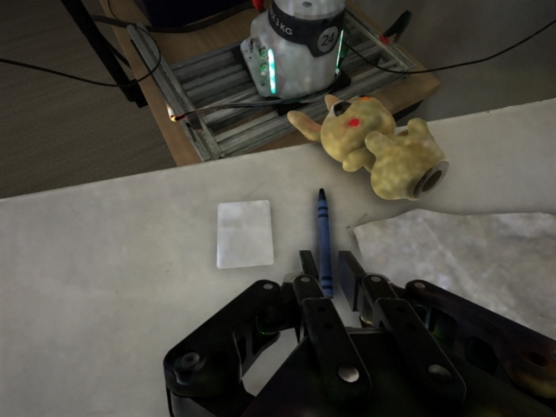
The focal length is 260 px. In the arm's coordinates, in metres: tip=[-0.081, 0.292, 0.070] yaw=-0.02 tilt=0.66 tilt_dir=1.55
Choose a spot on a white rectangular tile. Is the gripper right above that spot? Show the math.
White rectangular tile: pixel (245, 223)
Where the gripper would land: (321, 266)
Error right in the image ≈ -0.055 m
Error up in the image ≈ 0.033 m
Image right, in the arm's axes = (cos(yaw), sin(yaw)) = (cos(-0.02), sin(-0.02)) = (1.000, -0.020)
Image up, in the arm's axes = (-sin(yaw), cos(yaw)) = (0.020, 1.000)
Move = error right * image right + error up * image up = -0.055 * (1.000, -0.020) + 0.033 * (0.020, 1.000) = (-0.054, 0.034) m
Goal = tip + move = (-0.081, 0.292) + (-0.054, 0.034) = (-0.135, 0.326) m
Distance to move = sqrt((-0.054)^2 + 0.034^2) = 0.064 m
Lined up (within 0.02 m)? 0.064 >= 0.02, so no
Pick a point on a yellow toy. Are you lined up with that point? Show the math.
Yellow toy: pixel (357, 118)
Where the gripper would land: (321, 266)
Error right in the image ≈ 0.026 m
Error up in the image ≈ 0.099 m
Image right, in the arm's axes = (cos(yaw), sin(yaw)) = (cos(-0.02), sin(-0.02)) = (1.000, -0.020)
Image up, in the arm's axes = (-sin(yaw), cos(yaw)) = (0.020, 1.000)
Move = error right * image right + error up * image up = 0.026 * (1.000, -0.020) + 0.099 * (0.020, 1.000) = (0.028, 0.098) m
Goal = tip + move = (-0.081, 0.292) + (0.028, 0.098) = (-0.053, 0.390) m
Distance to move = sqrt(0.028^2 + 0.098^2) = 0.102 m
Lined up (within 0.02 m)? 0.102 >= 0.02, so no
